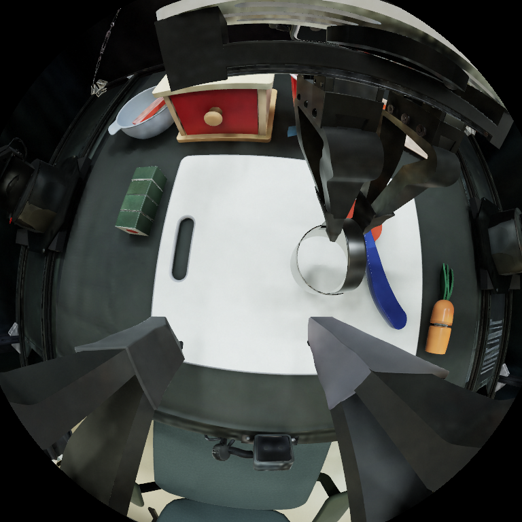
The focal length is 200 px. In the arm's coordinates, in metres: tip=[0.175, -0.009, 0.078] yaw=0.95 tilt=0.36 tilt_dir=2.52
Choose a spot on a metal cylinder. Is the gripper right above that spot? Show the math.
Metal cylinder: at (357, 251)
Where the gripper would land: (256, 305)
Error right in the image ≈ 0.060 m
Error up in the image ≈ 0.035 m
Image right, in the arm's axes = (cos(yaw), sin(yaw)) = (cos(0.95), sin(0.95)) = (0.582, 0.813)
Image up, in the arm's axes = (-sin(yaw), cos(yaw)) = (-0.813, 0.582)
Move = error right * image right + error up * image up = 0.060 * (0.582, 0.813) + 0.035 * (-0.813, 0.582) = (0.006, 0.069) m
Goal = tip + move = (0.175, -0.009) + (0.006, 0.069) = (0.181, 0.060) m
Distance to move = sqrt(0.006^2 + 0.069^2) = 0.069 m
Lined up (within 0.02 m)? 0.069 >= 0.02, so no
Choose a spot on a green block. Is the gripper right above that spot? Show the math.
Green block: at (142, 222)
Where the gripper would land: (256, 305)
Error right in the image ≈ -0.141 m
Error up in the image ≈ 0.096 m
Image right, in the arm's axes = (cos(yaw), sin(yaw)) = (cos(0.95), sin(0.95)) = (0.582, 0.813)
Image up, in the arm's axes = (-sin(yaw), cos(yaw)) = (-0.813, 0.582)
Move = error right * image right + error up * image up = -0.141 * (0.582, 0.813) + 0.096 * (-0.813, 0.582) = (-0.160, -0.059) m
Goal = tip + move = (0.175, -0.009) + (-0.160, -0.059) = (0.015, -0.068) m
Distance to move = sqrt((-0.160)^2 + (-0.059)^2) = 0.171 m
Lined up (within 0.02 m)? 0.171 >= 0.02, so no
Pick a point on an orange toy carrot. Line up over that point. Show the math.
Orange toy carrot: at (440, 307)
Where the gripper would land: (256, 305)
Error right in the image ≈ 0.260 m
Error up in the image ≈ -0.021 m
Image right, in the arm's axes = (cos(yaw), sin(yaw)) = (cos(0.95), sin(0.95)) = (0.582, 0.813)
Image up, in the arm's axes = (-sin(yaw), cos(yaw)) = (-0.813, 0.582)
Move = error right * image right + error up * image up = 0.260 * (0.582, 0.813) + (-0.021) * (-0.813, 0.582) = (0.168, 0.199) m
Goal = tip + move = (0.175, -0.009) + (0.168, 0.199) = (0.343, 0.190) m
Distance to move = sqrt(0.168^2 + 0.199^2) = 0.260 m
Lined up already (within 0.02 m)? 0.260 >= 0.02, so no
